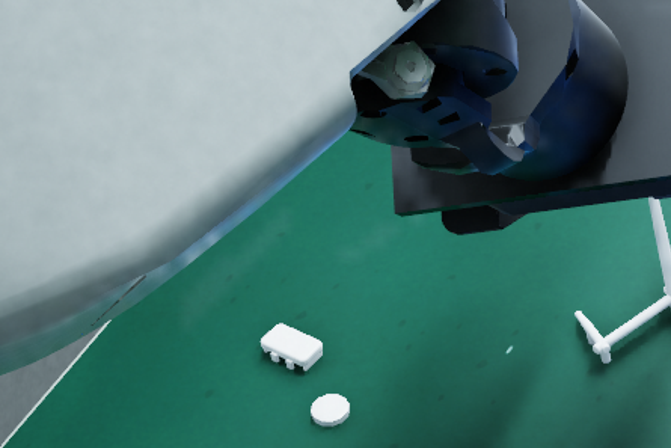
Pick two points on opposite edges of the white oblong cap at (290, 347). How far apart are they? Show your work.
Actual span ≈ 2.4 cm
Edges: (265, 335), (316, 360)
Span in the image = sqrt((316 - 265)^2 + (360 - 335)^2) = 57 px
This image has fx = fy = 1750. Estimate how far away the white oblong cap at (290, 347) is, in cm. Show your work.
Depth = focal length * actual span / span in the image = 1750 * 2.4 / 57 = 73.7 cm
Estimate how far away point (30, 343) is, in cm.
36.8
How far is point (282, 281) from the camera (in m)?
0.745
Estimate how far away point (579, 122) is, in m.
0.509
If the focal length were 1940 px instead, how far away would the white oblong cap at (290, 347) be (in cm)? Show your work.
Depth = focal length * actual span / span in the image = 1940 * 2.4 / 57 = 81.7 cm
